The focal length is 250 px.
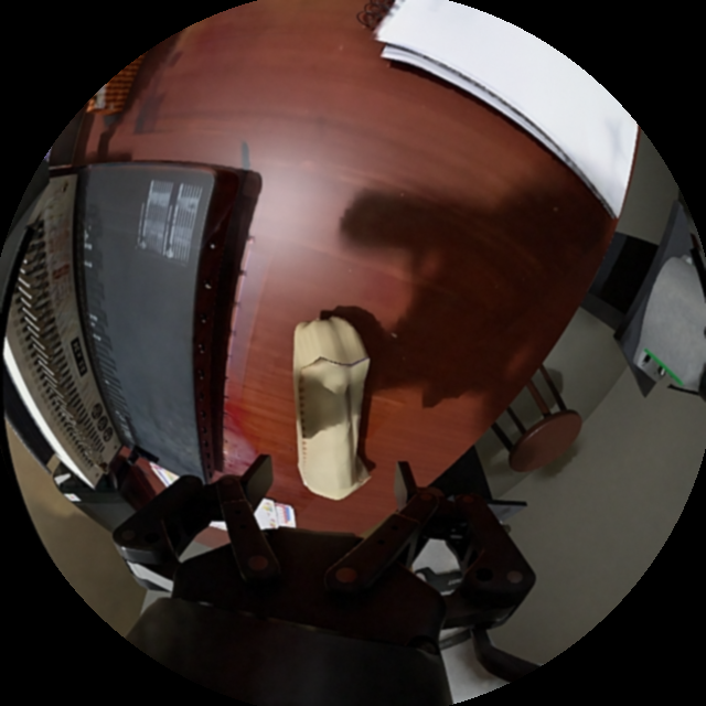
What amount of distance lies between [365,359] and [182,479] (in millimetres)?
119

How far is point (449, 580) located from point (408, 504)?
38.0cm

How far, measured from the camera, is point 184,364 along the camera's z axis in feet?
0.517

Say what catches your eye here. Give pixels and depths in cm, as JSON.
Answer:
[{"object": "stool", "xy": [553, 437], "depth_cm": 65.6}]

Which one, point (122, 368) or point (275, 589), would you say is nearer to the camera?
point (275, 589)

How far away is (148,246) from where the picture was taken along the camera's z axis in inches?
4.40

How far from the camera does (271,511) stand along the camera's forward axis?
358 millimetres

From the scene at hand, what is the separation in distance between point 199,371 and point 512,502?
55.6cm

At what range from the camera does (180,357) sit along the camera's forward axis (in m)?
0.155

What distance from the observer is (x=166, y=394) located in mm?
176

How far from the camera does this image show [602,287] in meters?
0.240

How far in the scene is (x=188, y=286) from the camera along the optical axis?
0.416ft

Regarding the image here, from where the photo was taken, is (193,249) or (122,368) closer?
(193,249)

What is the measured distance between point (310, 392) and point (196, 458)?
18.7cm

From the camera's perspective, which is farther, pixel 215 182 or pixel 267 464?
pixel 267 464

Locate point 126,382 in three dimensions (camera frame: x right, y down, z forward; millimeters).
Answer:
(-220, 28, 174)

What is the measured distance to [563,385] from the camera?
3.627 feet

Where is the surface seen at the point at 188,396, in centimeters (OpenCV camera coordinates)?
(-13.6, 3.6, 17.5)
